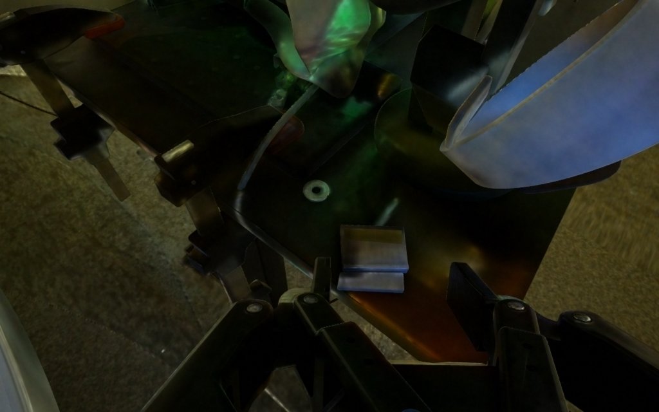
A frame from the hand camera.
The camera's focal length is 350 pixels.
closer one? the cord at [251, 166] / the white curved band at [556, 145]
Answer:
white curved band
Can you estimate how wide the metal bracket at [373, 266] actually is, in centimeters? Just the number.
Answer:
4.0
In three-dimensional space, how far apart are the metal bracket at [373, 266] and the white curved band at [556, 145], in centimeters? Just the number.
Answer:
11.7
